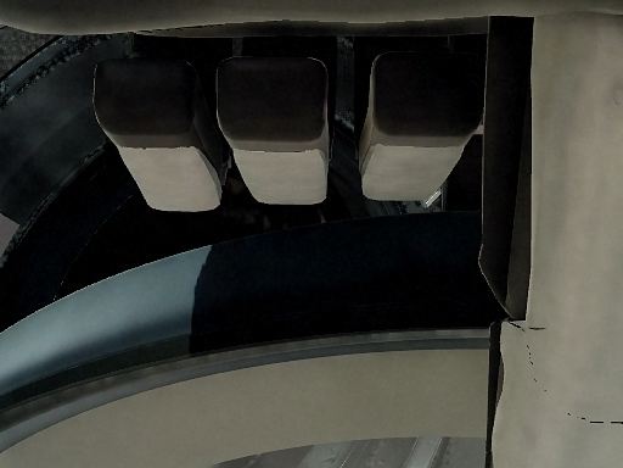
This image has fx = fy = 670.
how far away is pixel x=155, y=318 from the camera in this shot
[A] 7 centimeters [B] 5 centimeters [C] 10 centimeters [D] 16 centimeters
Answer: D
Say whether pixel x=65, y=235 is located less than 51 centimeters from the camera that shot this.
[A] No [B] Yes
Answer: B
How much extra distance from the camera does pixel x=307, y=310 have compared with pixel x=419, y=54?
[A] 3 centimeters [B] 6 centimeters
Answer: B
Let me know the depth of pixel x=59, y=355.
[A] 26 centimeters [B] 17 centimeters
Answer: B
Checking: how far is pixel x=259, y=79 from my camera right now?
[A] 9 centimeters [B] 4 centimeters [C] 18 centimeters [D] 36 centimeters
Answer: A
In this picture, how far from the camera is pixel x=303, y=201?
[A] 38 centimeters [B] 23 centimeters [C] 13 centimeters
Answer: C
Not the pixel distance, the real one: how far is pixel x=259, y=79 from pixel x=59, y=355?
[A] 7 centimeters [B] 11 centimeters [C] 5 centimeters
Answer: B
